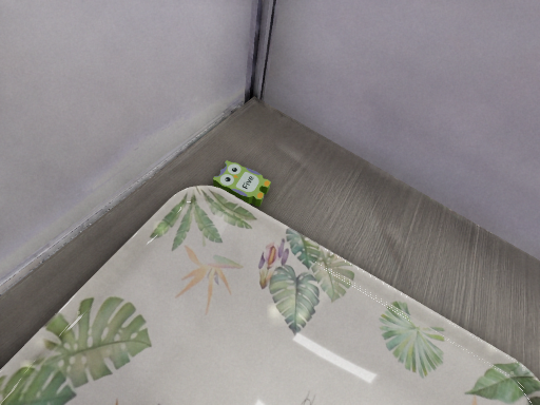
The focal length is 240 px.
### Along the viewing direction, how far away is point (116, 345) in m? Answer in a sentence.
From where the picture was taken, point (116, 345) is about 0.209 meters away.

### Which of point (332, 339) and point (426, 92) is the camera farther from? Answer in a sentence.
From the camera's viewpoint, the farther of point (332, 339) and point (426, 92) is point (426, 92).

### Give me the depth of point (303, 205). Answer in m. Answer in a sentence.
Measured from the camera, point (303, 205) is 0.321 meters away.

### Point (145, 78) and point (16, 64): which is further from the camera? Answer in a sentence.
In this photo, of point (145, 78) and point (16, 64), the more distant one is point (145, 78).

### For this image, determine the depth of point (534, 322). Answer in m. Answer in a sentence.
Point (534, 322) sits 0.287 meters from the camera.

### Distance between point (303, 205) and point (332, 339) please
Answer in m. Answer in a sentence.
A straight line from point (303, 205) to point (332, 339) would be 0.159 meters long.

